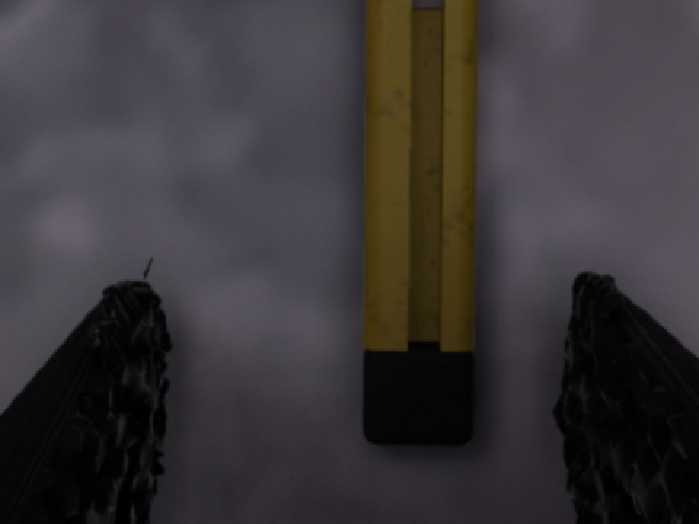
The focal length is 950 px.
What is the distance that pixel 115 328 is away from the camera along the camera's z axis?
88mm

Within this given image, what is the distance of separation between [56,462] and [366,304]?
0.051 m

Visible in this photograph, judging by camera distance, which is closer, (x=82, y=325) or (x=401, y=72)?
(x=82, y=325)

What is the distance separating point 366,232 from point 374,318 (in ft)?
0.035

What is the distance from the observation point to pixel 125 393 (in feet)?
0.301

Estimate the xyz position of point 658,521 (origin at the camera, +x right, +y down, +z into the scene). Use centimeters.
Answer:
(2.6, 2.2, 8.2)

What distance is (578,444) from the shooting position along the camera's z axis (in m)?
0.107

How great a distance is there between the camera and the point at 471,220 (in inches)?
4.56

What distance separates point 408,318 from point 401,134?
0.023 meters

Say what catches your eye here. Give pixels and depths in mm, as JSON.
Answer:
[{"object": "yellow utility knife", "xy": [433, 191], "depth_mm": 118}]

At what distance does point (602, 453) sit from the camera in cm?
9.8

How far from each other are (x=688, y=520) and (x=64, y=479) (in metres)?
0.049

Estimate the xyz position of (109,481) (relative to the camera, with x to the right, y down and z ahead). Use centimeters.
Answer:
(-2.1, 2.0, 8.4)

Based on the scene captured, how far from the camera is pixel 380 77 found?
0.377 ft

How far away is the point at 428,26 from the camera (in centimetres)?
11.8

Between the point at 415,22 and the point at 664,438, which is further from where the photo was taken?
the point at 415,22

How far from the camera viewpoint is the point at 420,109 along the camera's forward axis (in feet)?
0.387
